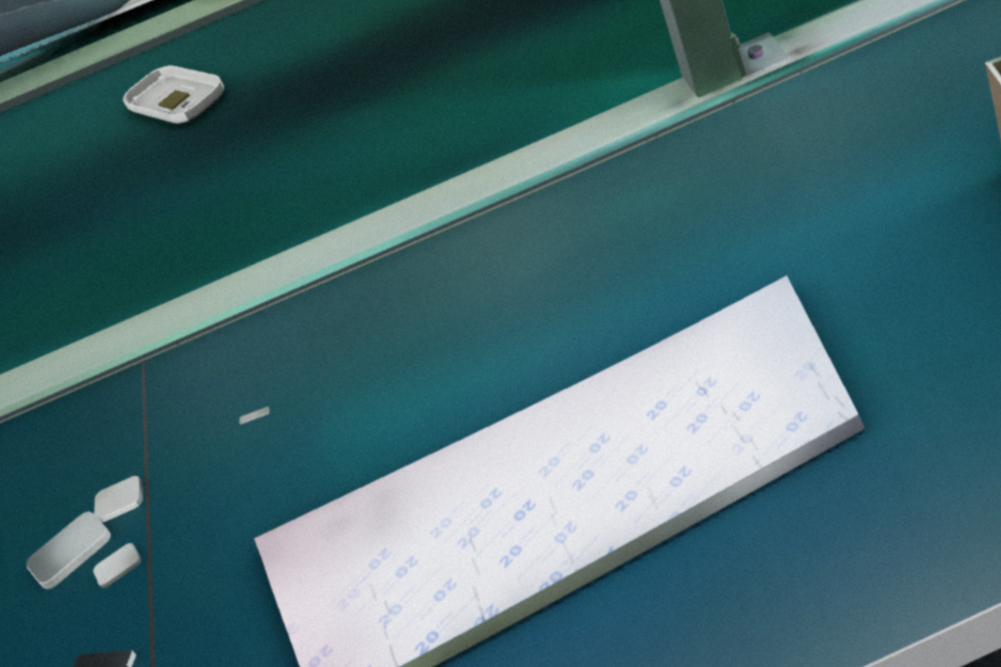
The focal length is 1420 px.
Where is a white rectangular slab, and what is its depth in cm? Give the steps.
Pixel: (445, 572)
Edge pixels: (287, 630), (831, 362)
Apparent size = √((831 − 287)² + (630 − 362)²) = 606 px
True size ≈ 31.1 cm
Depth = focal length × true size ÷ apparent size = 1420 × 31.1 ÷ 606 = 72.9 cm
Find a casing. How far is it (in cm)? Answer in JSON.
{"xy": [201, 89], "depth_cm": 122.4}
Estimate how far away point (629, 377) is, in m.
0.785
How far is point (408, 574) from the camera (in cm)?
72.3
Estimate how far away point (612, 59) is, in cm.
106.7
